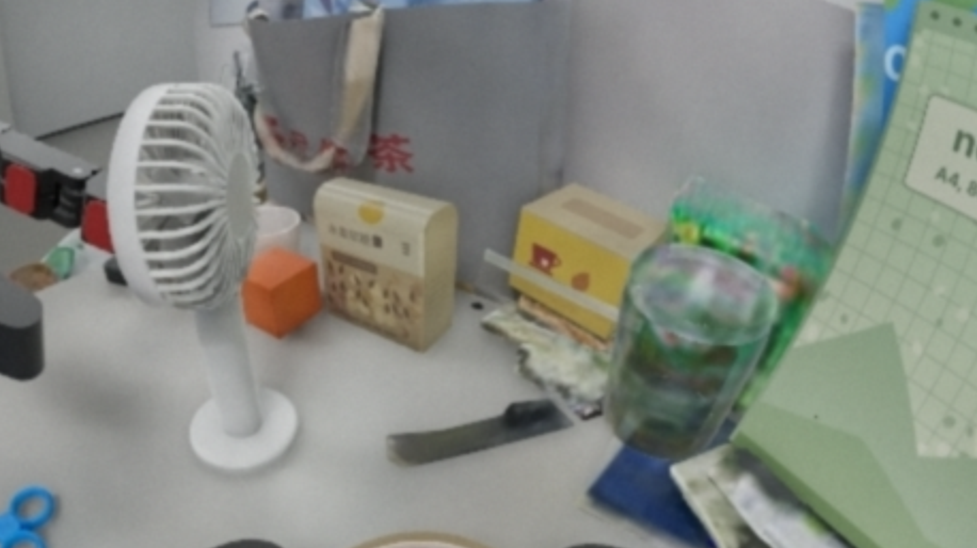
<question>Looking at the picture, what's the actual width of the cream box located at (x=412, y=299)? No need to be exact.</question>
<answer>10 cm</answer>
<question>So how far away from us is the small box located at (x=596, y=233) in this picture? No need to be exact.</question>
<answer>34 cm</answer>
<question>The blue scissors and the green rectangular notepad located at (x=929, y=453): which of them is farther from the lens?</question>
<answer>the blue scissors</answer>
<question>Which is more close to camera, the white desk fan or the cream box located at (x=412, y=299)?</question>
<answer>the white desk fan</answer>
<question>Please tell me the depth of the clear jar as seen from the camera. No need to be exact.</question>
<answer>23 cm</answer>
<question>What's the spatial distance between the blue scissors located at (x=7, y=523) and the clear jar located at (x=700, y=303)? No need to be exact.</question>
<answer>41 cm</answer>
